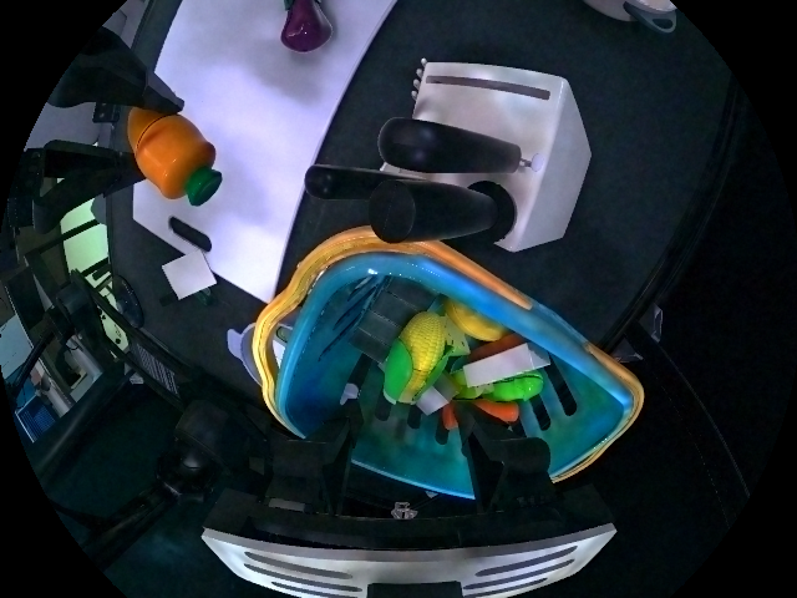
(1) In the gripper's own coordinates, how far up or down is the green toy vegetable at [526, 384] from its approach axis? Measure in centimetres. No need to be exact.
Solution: 2 down
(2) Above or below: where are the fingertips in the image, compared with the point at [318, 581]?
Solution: above
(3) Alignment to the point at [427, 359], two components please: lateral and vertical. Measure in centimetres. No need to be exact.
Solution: 1 right and 2 up
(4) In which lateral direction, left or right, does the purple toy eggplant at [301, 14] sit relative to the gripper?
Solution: left
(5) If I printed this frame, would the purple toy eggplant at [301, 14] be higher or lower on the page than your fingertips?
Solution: higher
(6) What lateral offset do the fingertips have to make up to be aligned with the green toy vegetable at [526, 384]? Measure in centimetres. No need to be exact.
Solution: 11 right
